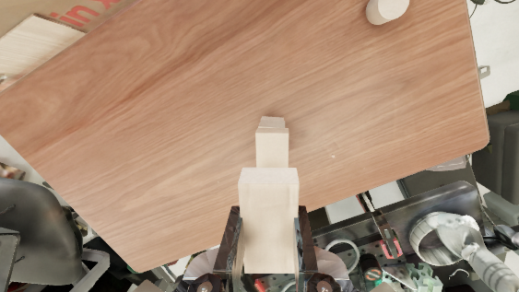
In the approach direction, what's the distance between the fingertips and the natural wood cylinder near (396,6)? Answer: The natural wood cylinder near (396,6) is 12.4 cm ahead.
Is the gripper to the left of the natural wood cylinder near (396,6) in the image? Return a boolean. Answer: True
